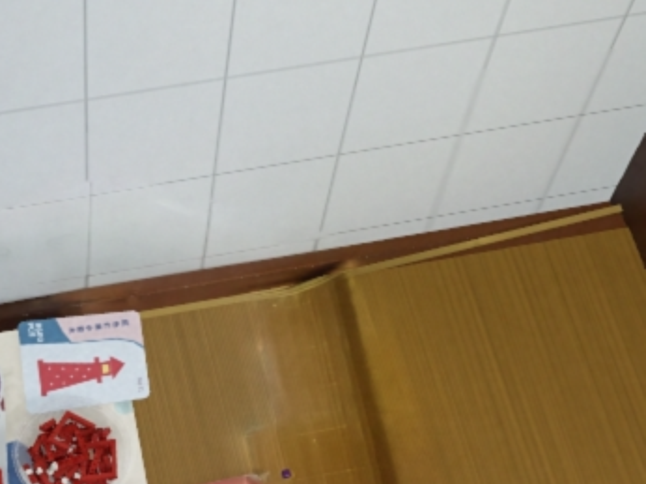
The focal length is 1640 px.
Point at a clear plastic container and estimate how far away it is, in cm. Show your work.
Pixel: (90, 410)
Edges: (13, 452), (130, 452)
Apparent size = 130 - 13 = 117 px
Actual size ≈ 16.6 cm
Depth = focal length * actual size / apparent size = 1640 * 16.6 / 117 = 232.7 cm
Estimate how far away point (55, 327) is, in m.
2.481
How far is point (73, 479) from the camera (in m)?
2.331
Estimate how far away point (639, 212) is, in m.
2.862
